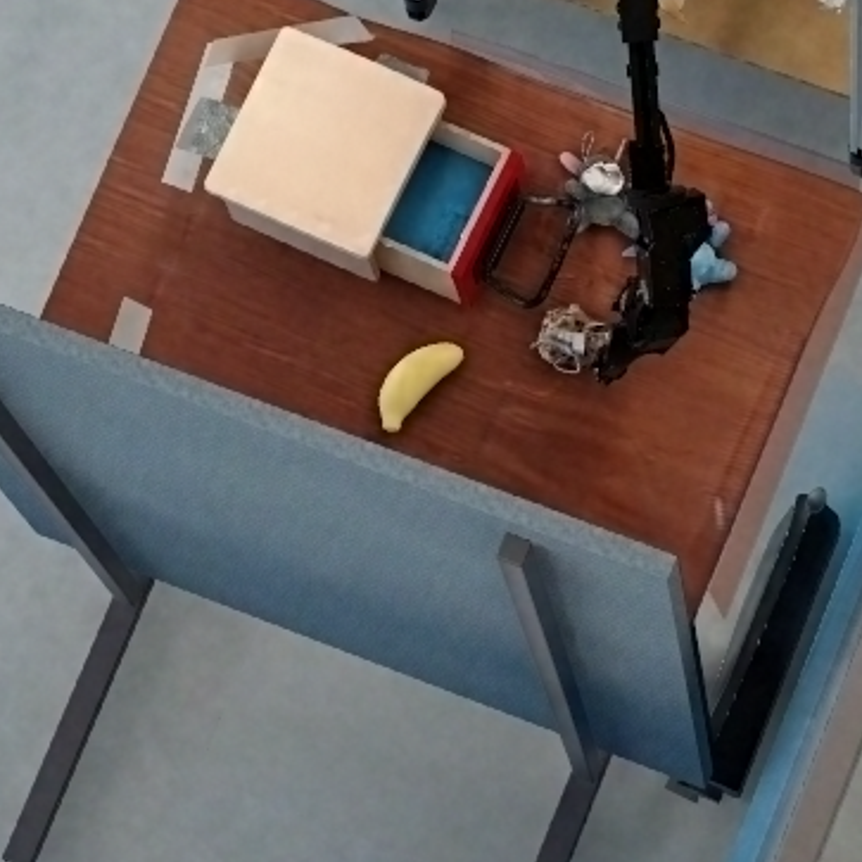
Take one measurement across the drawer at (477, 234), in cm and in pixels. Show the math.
Real span: about 13.6 cm
Edge pixels: (449, 298), (515, 151)
Span in pixels = sqrt((515 - 449)^2 + (298 - 151)^2) = 161 px
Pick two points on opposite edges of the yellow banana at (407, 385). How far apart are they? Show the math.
Real span: about 8.0 cm
Edge pixels: (382, 412), (448, 342)
Span in pixels = sqrt((448 - 382)^2 + (412 - 342)^2) = 96 px
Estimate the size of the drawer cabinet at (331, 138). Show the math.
Real span: about 16.7 cm
Edge pixels: (286, 242), (366, 59)
Span in pixels = sqrt((366 - 286)^2 + (242 - 59)^2) = 200 px
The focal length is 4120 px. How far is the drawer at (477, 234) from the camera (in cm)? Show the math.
Depth = focal length * real span / span in pixels = 4120 * 13.6 / 161 = 348.0 cm
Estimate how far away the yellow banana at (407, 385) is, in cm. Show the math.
Depth = focal length * real span / span in pixels = 4120 * 8.0 / 96 = 343.3 cm
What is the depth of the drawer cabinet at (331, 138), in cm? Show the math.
Depth = focal length * real span / span in pixels = 4120 * 16.7 / 200 = 344.0 cm
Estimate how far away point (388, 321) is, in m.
3.398
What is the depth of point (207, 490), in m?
3.418
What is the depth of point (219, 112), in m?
3.455
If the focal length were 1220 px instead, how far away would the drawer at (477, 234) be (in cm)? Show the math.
Depth = focal length * real span / span in pixels = 1220 * 13.6 / 161 = 103.1 cm
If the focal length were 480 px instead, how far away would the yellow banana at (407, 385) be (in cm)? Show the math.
Depth = focal length * real span / span in pixels = 480 * 8.0 / 96 = 40.0 cm
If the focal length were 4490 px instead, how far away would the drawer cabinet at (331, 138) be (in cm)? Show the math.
Depth = focal length * real span / span in pixels = 4490 * 16.7 / 200 = 374.9 cm
